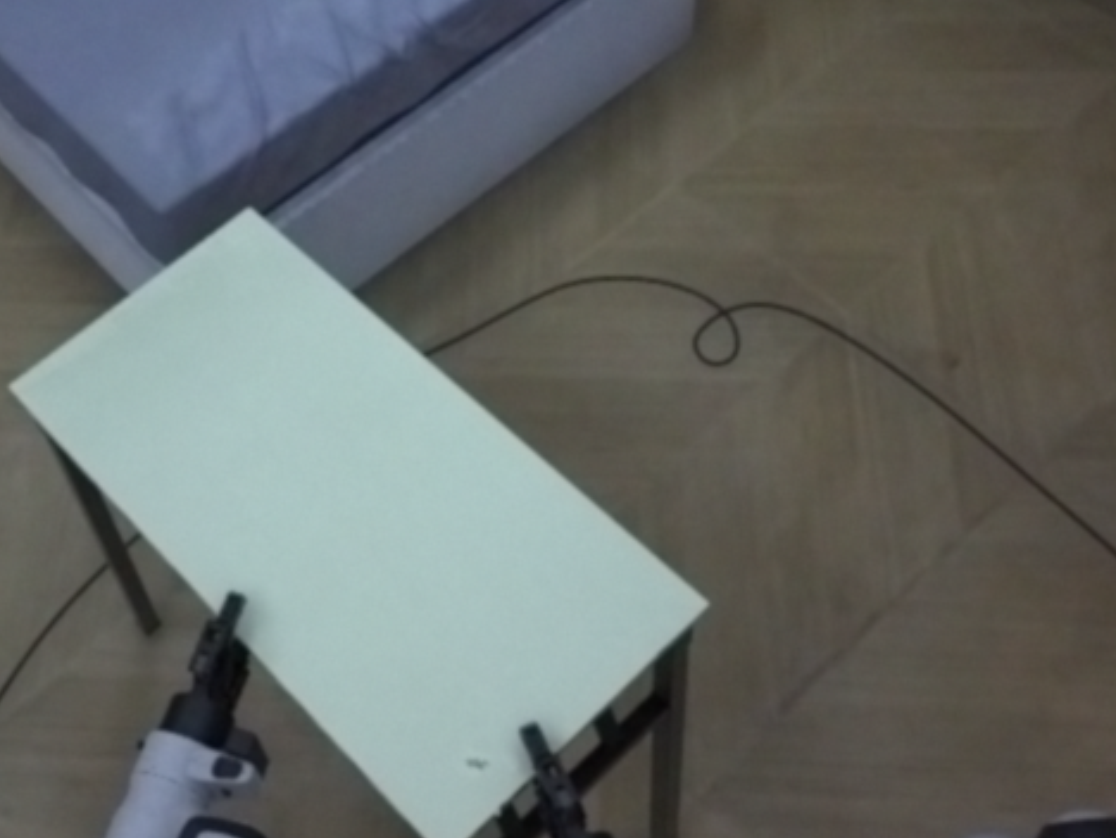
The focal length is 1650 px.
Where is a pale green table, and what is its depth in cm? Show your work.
Position in the image: (355, 565)
Edges: (281, 683), (511, 433)
Span in the image = √((511 − 281)² + (683 − 433)²) = 340 px
True span ≈ 39.4 cm
Depth = focal length × true span ÷ span in the image = 1650 × 39.4 ÷ 340 = 191.2 cm
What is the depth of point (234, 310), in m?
2.10
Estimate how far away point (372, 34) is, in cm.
277.9
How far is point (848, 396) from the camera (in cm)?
277.9
